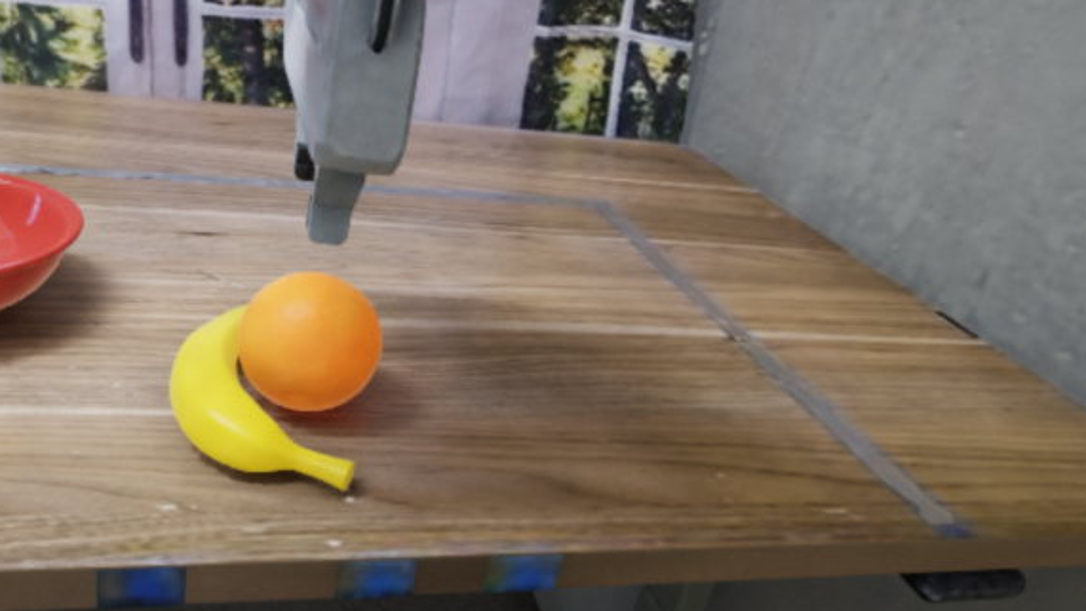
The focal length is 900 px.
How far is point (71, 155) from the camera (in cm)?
79.8
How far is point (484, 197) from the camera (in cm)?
85.9
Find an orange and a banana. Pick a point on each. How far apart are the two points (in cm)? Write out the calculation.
Orange: pixel (290, 339), depth ≈ 45.1 cm
Banana: pixel (244, 436), depth ≈ 42.1 cm
Difference in the image plane ≈ 4.7 cm
Depth difference = 45.1 - 42.1 = 3.0 cm
Total distance = √(difference in the image plane² + depth difference²) = √(4.7² + 3.0²) = 5.6 cm
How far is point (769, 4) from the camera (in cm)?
102.5
